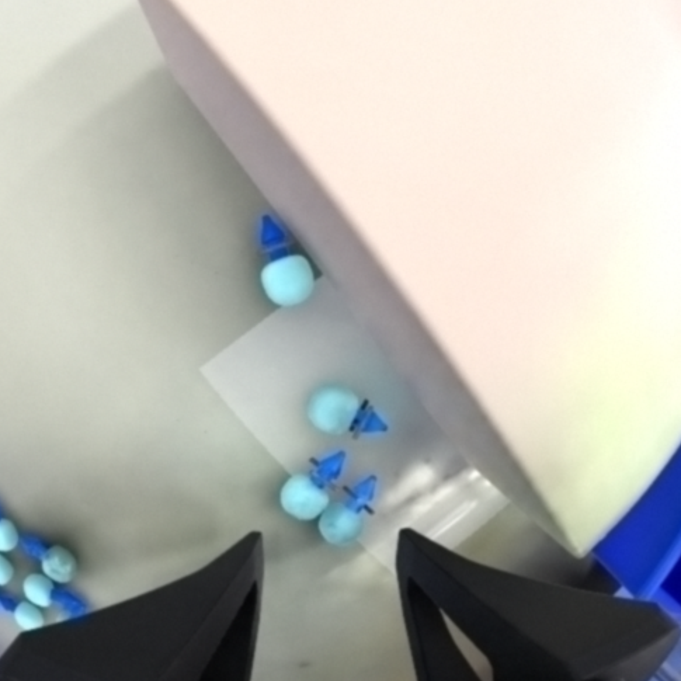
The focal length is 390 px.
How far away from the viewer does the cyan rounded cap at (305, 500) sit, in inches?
around 4.1 inches
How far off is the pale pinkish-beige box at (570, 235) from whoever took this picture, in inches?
around 2.0 inches
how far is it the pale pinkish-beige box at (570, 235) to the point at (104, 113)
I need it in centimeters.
around 11.9 centimeters
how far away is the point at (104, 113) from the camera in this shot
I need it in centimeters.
around 8.5 centimeters
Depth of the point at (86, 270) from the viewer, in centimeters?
around 9.2 centimeters
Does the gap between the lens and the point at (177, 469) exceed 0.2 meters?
no
